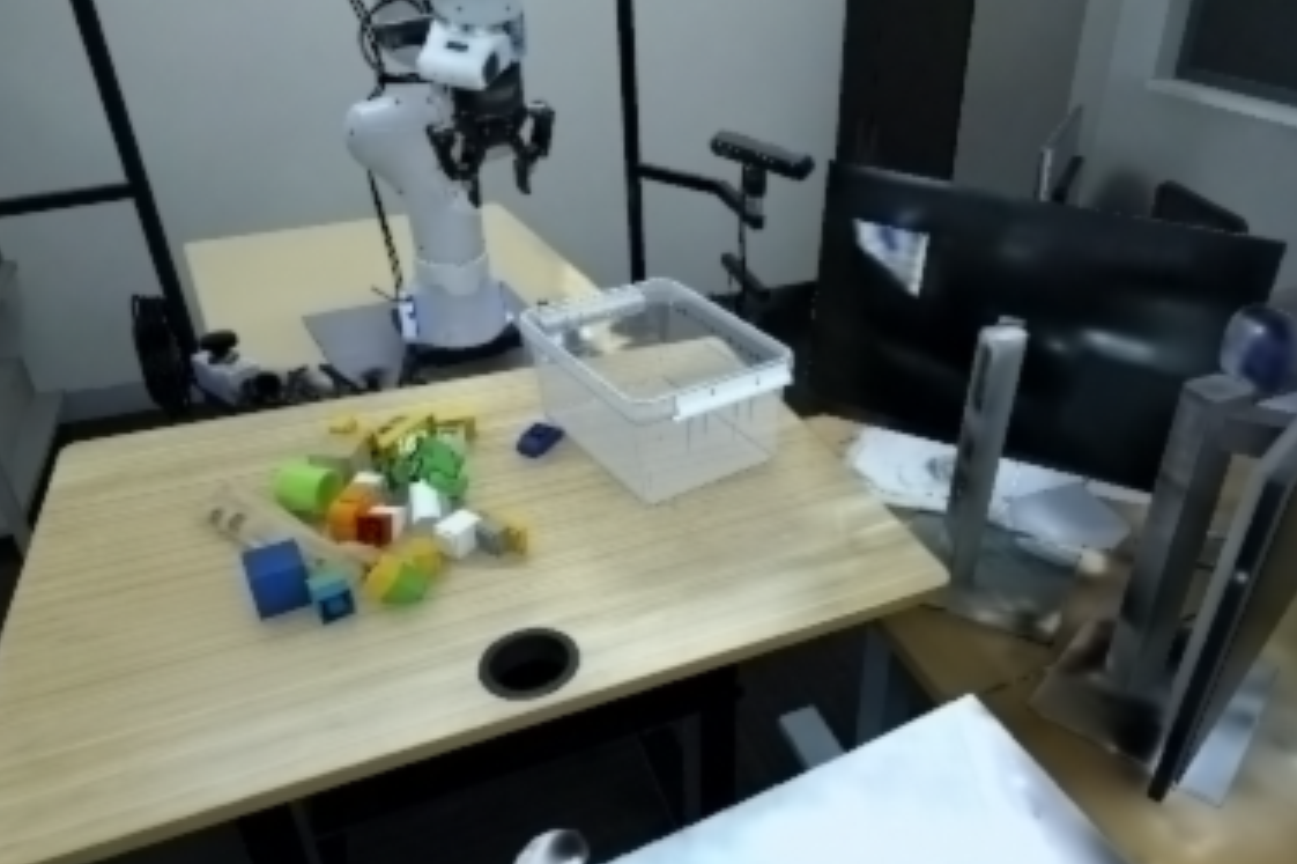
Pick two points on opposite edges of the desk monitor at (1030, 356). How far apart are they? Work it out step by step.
True span ≈ 53.2 cm
Endpoints: (982, 623), (1058, 201)
Span in the image = sqrt((1058 - 982)^2 + (623 - 201)^2) = 429 px
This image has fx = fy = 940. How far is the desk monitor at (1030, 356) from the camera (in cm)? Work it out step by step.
Depth = focal length * true span / span in the image = 940 * 53.2 / 429 = 116.6 cm
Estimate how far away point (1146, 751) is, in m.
1.04
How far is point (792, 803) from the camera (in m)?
0.64
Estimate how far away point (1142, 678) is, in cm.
111.6
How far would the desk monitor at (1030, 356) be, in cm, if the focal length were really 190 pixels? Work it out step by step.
Depth = focal length * true span / span in the image = 190 * 53.2 / 429 = 23.6 cm
